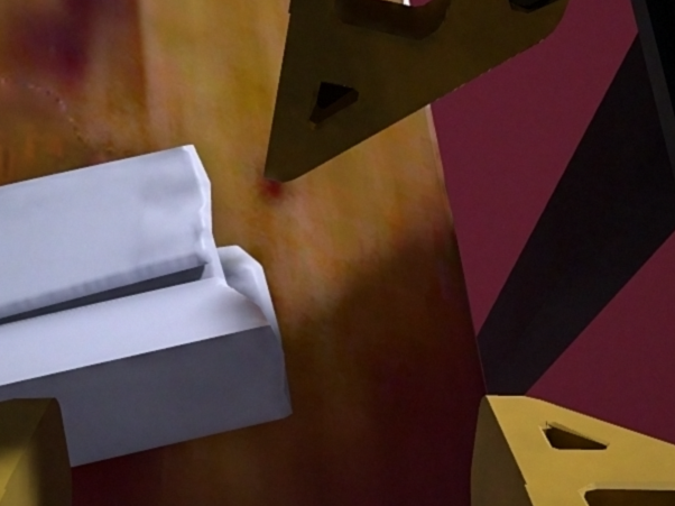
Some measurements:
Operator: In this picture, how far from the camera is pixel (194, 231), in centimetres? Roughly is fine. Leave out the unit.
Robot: 32
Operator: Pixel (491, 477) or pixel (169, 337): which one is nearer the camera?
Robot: pixel (491, 477)
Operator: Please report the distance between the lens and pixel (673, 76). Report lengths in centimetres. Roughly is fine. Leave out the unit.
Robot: 33
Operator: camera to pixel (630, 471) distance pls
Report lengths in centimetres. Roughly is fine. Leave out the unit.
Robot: 9
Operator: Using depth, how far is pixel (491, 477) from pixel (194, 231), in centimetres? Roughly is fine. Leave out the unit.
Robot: 23
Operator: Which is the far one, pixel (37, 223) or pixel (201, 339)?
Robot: pixel (37, 223)
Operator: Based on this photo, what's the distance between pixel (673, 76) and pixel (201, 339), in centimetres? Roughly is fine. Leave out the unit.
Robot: 17
